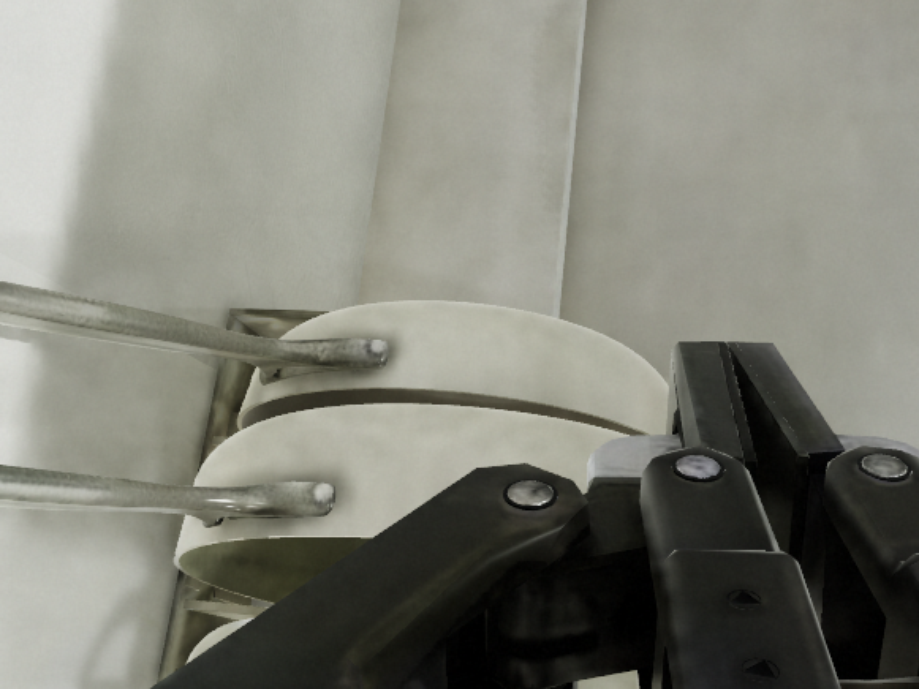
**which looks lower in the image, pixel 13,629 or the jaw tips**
pixel 13,629

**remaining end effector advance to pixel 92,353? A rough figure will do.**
about 36 cm

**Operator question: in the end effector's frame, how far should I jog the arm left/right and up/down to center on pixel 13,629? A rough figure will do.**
left by 25 cm and down by 24 cm

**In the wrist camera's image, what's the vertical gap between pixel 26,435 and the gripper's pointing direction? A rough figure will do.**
down by 16 cm

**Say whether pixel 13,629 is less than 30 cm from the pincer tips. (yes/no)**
no

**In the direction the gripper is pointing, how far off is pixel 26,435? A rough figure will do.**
about 30 cm

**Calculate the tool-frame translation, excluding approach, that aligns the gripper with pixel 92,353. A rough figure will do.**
left by 23 cm and down by 15 cm

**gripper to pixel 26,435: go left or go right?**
left

